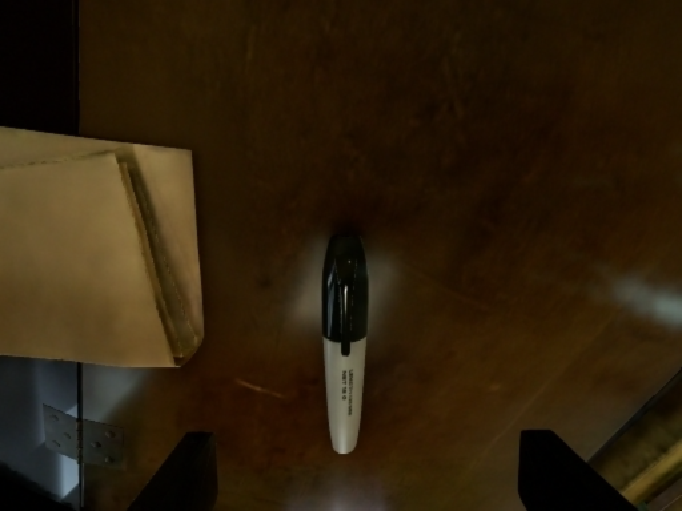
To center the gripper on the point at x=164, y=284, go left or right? left
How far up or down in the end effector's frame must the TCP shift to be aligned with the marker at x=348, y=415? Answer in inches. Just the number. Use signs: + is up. -1.4
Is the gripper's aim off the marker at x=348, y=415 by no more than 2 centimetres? no
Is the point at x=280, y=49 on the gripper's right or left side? left
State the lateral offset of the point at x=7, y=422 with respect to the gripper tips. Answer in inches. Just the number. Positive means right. -9.5
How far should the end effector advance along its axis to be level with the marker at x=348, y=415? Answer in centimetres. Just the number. 4.3
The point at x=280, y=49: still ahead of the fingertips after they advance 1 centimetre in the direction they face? yes
